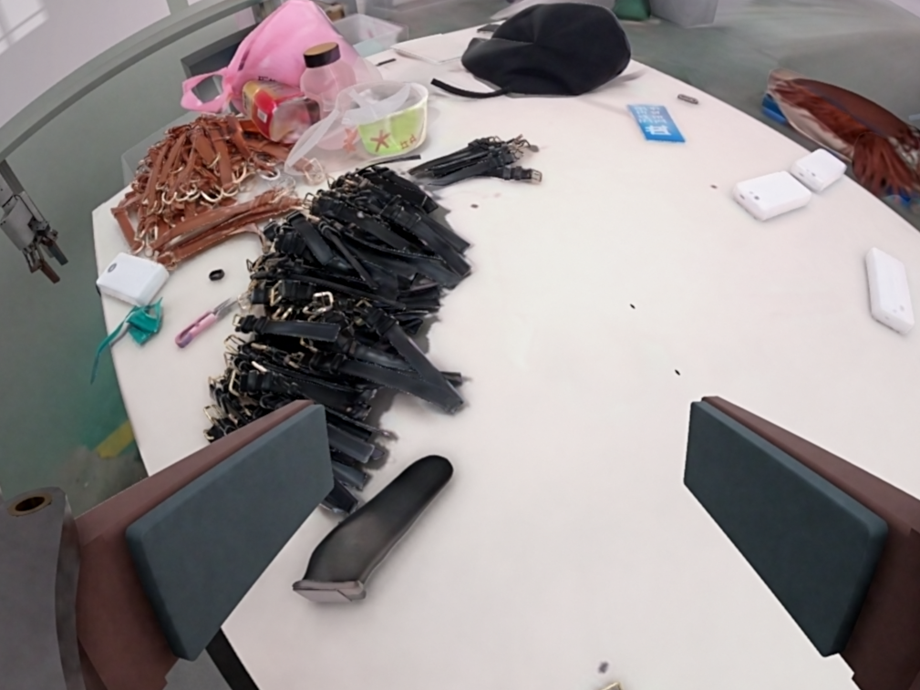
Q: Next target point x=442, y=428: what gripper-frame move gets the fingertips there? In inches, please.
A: left 2.7, down 4.0, forward 13.1
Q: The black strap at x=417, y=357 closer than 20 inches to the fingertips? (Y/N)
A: Y
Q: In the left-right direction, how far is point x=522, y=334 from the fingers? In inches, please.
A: right 0.5
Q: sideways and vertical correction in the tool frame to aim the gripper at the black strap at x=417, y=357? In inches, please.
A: left 3.7, down 1.4
